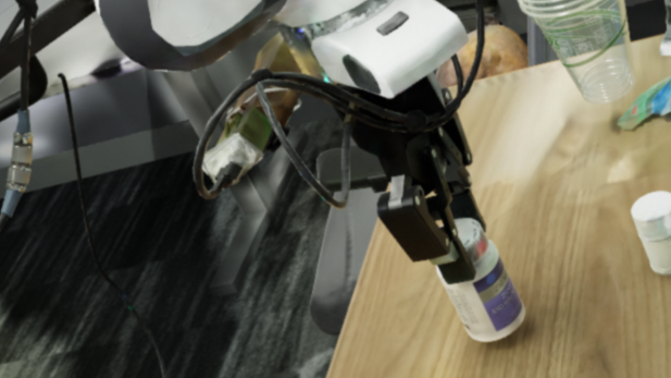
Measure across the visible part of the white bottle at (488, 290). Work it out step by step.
True span ≈ 4.5 cm
Opposite edges: (455, 308), (511, 279)
Span in pixels = √((511 − 455)² + (308 − 279)²) = 63 px
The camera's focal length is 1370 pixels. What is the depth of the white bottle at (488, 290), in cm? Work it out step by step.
Depth = focal length × true span / span in pixels = 1370 × 4.5 / 63 = 97.9 cm
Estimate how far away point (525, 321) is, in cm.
101.3
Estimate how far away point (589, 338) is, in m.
0.971
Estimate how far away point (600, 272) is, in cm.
102.4
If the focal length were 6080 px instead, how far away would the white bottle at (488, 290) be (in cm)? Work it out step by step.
Depth = focal length × true span / span in pixels = 6080 × 4.5 / 63 = 434.3 cm
